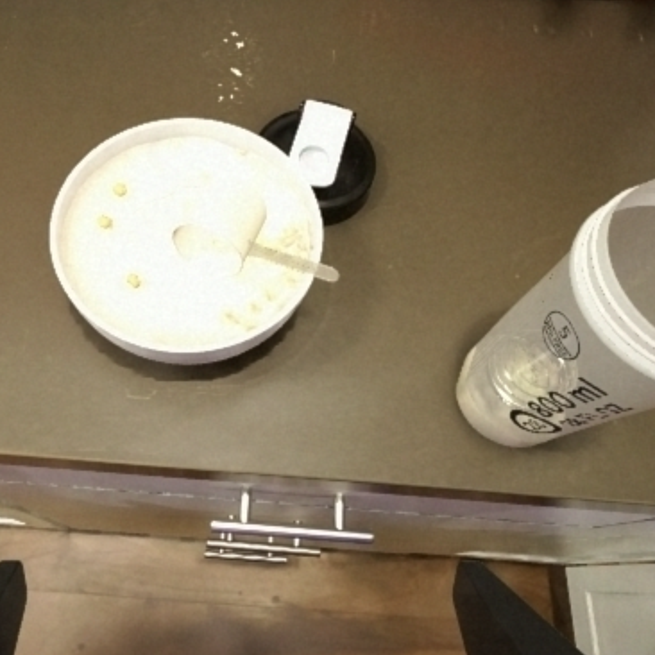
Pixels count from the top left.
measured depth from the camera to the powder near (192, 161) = 40.4 centimetres
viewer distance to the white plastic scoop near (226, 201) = 36.1 centimetres
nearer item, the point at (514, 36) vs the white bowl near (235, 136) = the white bowl near (235, 136)
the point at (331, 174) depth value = 42.8 centimetres
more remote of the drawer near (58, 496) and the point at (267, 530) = the drawer near (58, 496)
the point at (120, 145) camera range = 39.1 centimetres
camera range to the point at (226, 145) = 41.7 centimetres
